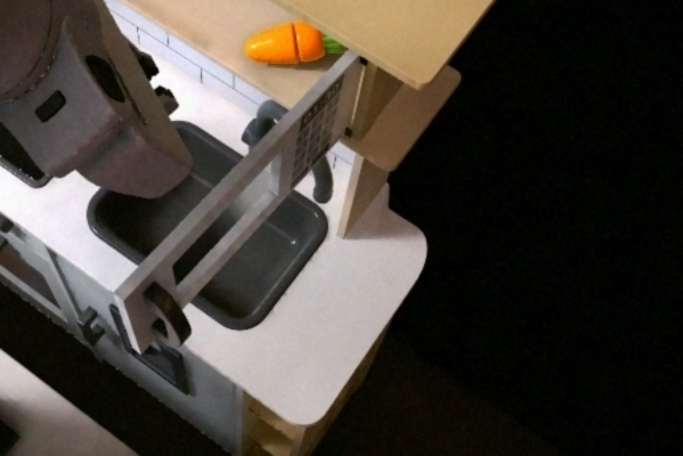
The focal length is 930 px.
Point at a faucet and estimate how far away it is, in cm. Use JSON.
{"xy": [324, 177], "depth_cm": 96.7}
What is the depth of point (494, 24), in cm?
188.1
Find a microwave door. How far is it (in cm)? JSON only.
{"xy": [213, 230], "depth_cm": 70.3}
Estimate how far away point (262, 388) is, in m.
0.97
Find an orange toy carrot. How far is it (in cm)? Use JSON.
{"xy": [266, 41], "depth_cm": 81.6}
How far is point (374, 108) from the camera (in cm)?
78.0
